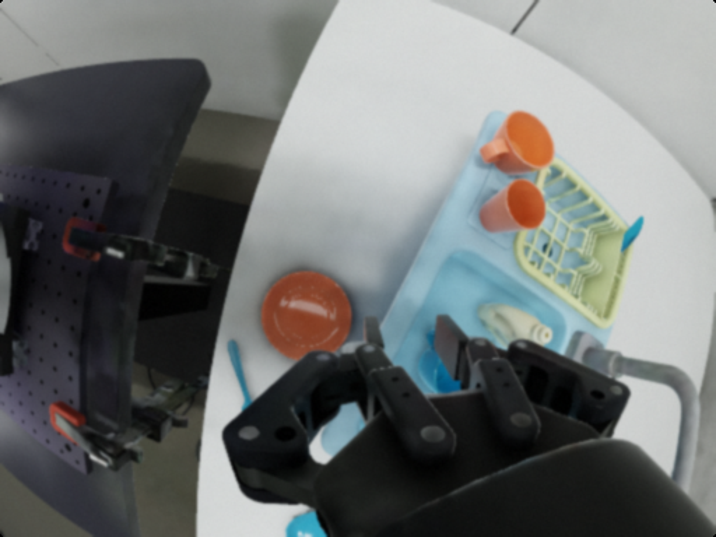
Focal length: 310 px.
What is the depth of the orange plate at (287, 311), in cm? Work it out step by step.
Physical size ~ 9.9 cm
Edge pixels: (262, 324), (349, 304)
Apparent size = sqrt((349 - 262)**2 + (324 - 304)**2) = 89 px
Distance from the camera = focal length * physical size / apparent size = 310 * 9.9 / 89 = 34.5 cm
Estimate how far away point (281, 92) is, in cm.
82.3
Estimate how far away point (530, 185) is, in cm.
21.4
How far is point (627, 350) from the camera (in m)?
0.395
